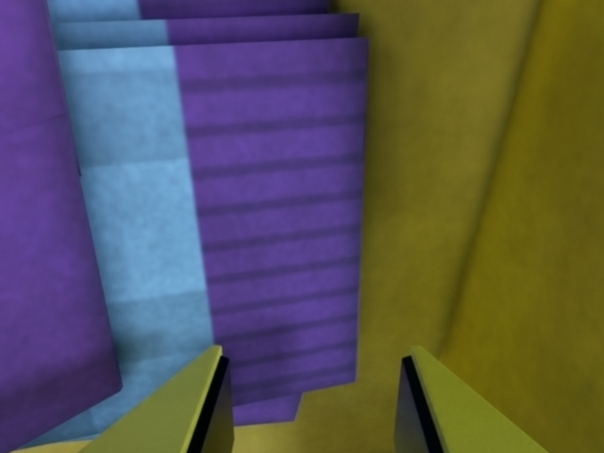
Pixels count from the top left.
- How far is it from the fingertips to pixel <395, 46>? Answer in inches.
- about 2.7 inches
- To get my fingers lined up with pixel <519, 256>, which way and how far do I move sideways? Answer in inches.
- 2.0 inches right
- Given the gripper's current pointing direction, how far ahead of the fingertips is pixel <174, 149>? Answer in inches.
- about 0.4 inches
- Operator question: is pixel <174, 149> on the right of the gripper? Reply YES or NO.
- NO
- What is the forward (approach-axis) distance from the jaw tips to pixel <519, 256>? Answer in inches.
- about 1.3 inches
